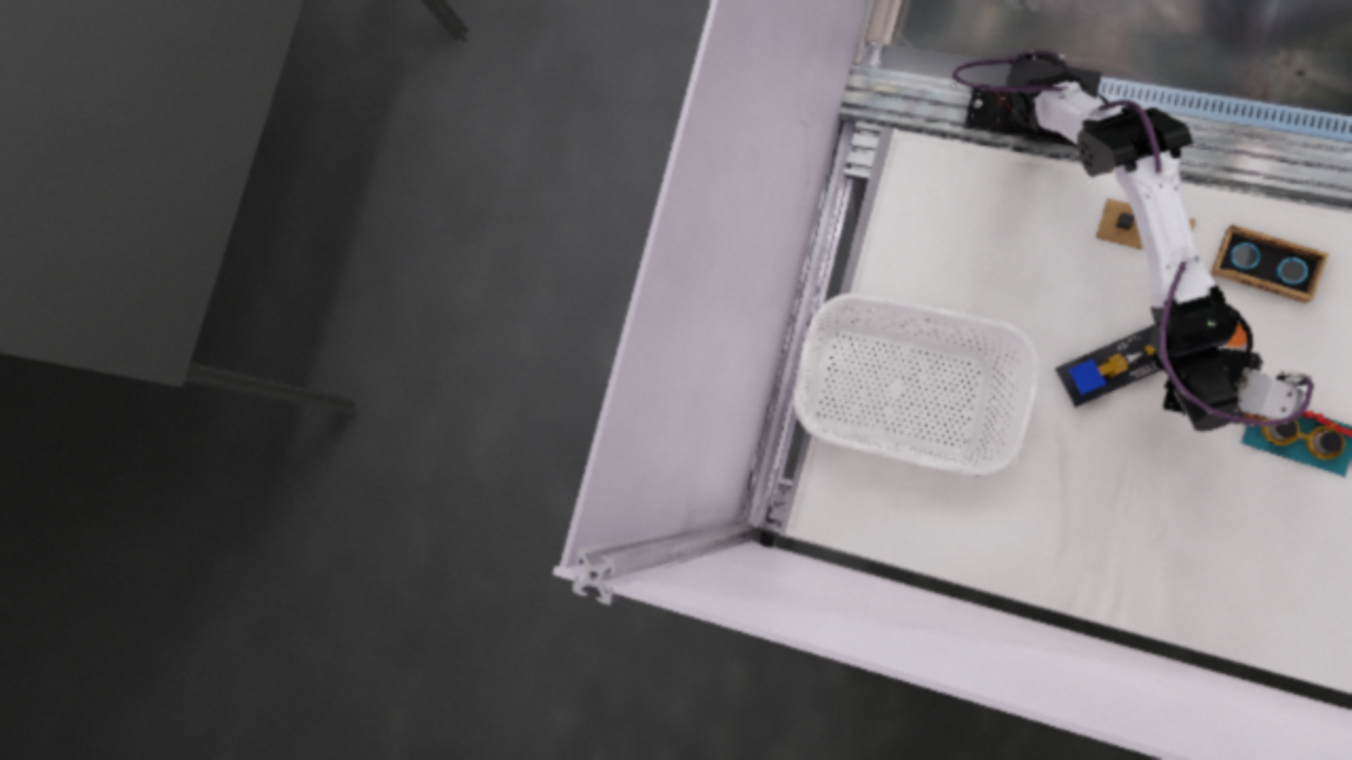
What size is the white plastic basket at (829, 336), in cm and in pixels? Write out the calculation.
Physical span ≈ 35.3 cm
Edge pixels: (799, 358), (1032, 408)
Span in pixels = √((1032 - 799)² + (408 - 358)²) = 238 px
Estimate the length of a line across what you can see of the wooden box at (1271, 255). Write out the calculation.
Physical span ≈ 8.1 cm
Edge pixels: (1261, 288), (1277, 238)
Span in pixels = √((1277 - 1261)² + (288 - 238)²) = 52 px
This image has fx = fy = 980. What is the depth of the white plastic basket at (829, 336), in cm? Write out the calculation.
Distance = focal length × physical span / span in pixels = 980 × 35.3 / 238 = 145.4 cm
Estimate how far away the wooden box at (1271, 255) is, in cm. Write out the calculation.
Distance = focal length × physical span / span in pixels = 980 × 8.1 / 52 = 152.7 cm
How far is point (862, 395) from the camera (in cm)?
159.2
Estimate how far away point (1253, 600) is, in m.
1.451
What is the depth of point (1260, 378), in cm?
125.9
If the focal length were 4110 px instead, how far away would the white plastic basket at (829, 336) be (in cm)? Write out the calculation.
Distance = focal length × physical span / span in pixels = 4110 × 35.3 / 238 = 609.6 cm
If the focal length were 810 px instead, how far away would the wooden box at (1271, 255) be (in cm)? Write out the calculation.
Distance = focal length × physical span / span in pixels = 810 × 8.1 / 52 = 126.2 cm
